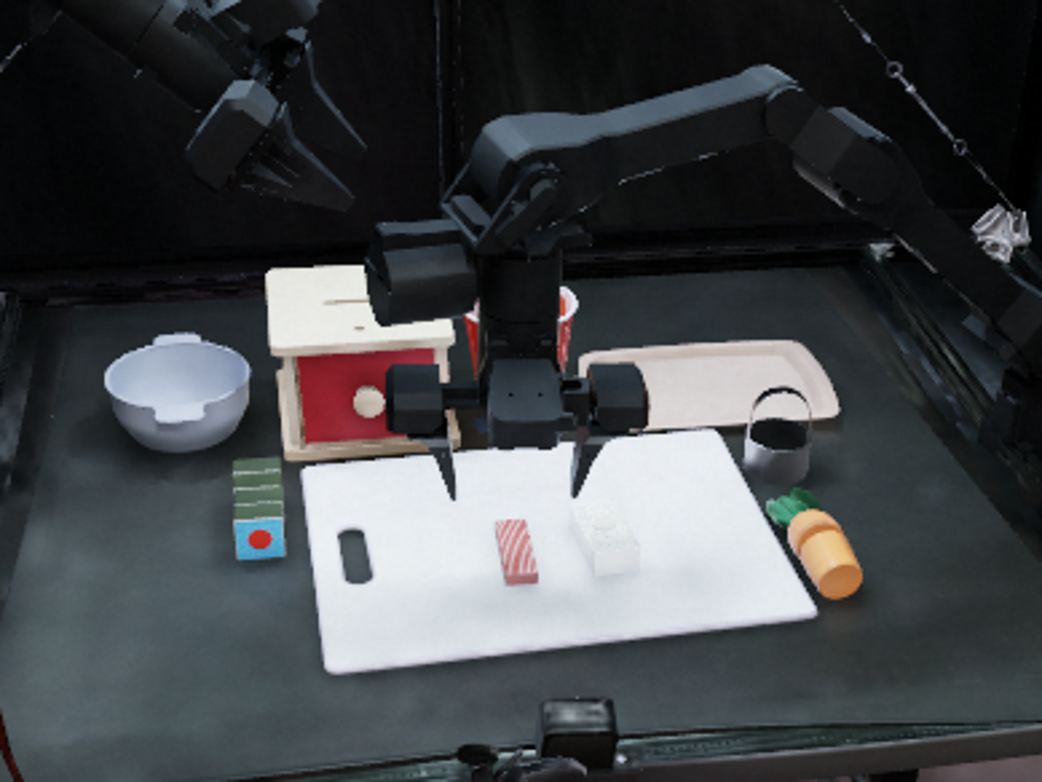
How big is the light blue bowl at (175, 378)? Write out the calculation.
Physical span ≈ 11.2 cm
Edges: (110, 393), (249, 393)
Span in pixels = 249 - 110 = 139 px
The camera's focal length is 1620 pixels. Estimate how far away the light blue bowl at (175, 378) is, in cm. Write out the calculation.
Depth = focal length × physical span / span in pixels = 1620 × 11.2 / 139 = 130.5 cm
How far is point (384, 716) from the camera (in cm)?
109.9
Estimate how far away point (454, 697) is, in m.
1.118
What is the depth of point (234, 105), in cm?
94.3
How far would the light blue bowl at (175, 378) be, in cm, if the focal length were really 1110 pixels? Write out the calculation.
Depth = focal length × physical span / span in pixels = 1110 × 11.2 / 139 = 89.4 cm
